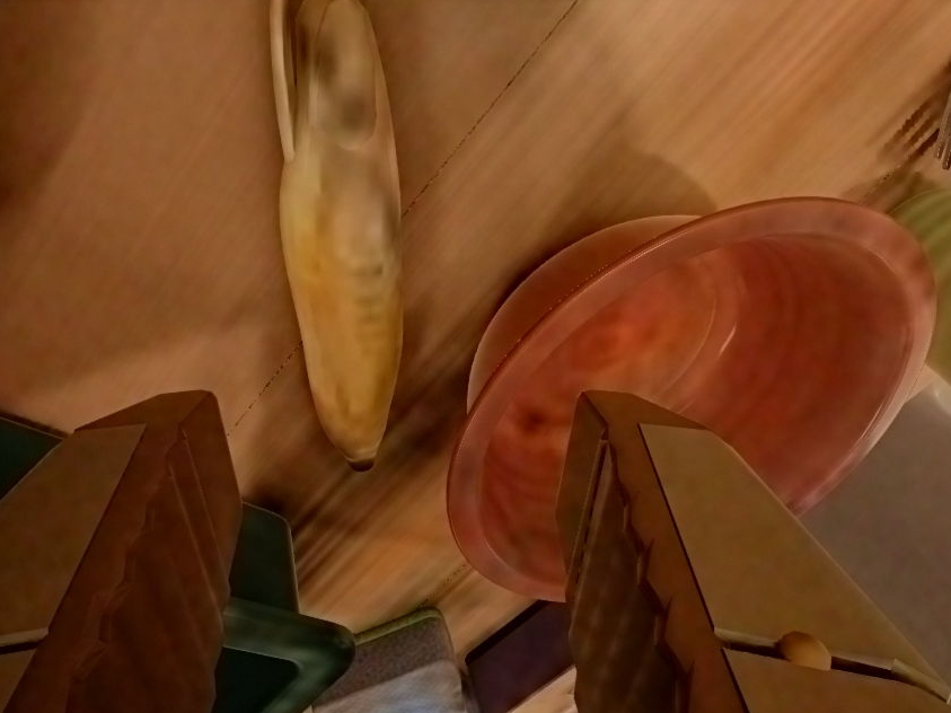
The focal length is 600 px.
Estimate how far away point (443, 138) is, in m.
0.186
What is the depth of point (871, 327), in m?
0.195
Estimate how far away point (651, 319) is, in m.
0.239
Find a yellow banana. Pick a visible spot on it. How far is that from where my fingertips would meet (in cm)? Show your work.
Where the fingertips would meet: pixel (398, 448), depth ≈ 8.7 cm
Yellow banana: pixel (345, 185), depth ≈ 15.8 cm
Forward = object depth - fingertip depth = 15.8 - 8.7 = 7.1 cm
Right of the fingertips ≈ -1.6 cm
Down from the fingertips ≈ -5.8 cm
Total distance = √(forward² + right² + down²) = √(7.1² + (-1.6)² + (-5.8)²) = 9.3 cm
